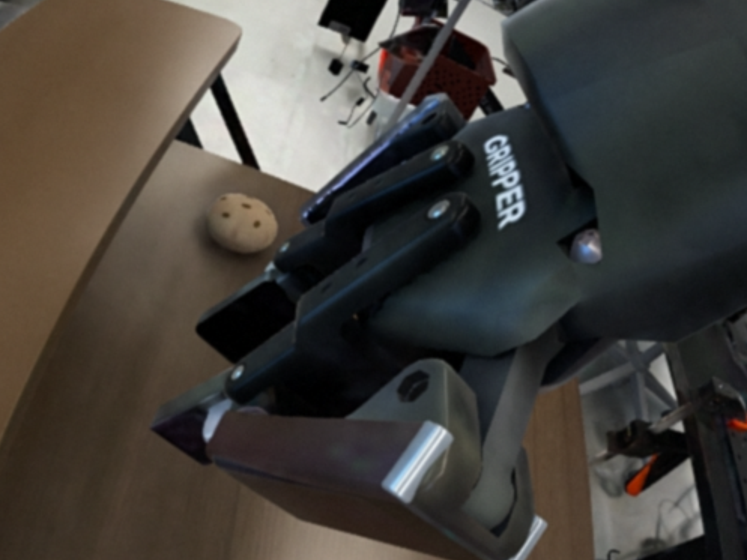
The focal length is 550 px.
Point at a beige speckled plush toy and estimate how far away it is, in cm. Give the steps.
Pixel: (238, 225)
Opposite edges: (207, 212), (276, 235)
Size in the image = √((276 − 207)² + (235 − 212)²) = 73 px
Real size ≈ 5.5 cm
Distance = focal length × real size / size in the image = 550 × 5.5 / 73 = 41.4 cm
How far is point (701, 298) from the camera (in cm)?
7.6
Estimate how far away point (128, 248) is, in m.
0.378
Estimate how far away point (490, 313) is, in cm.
8.2
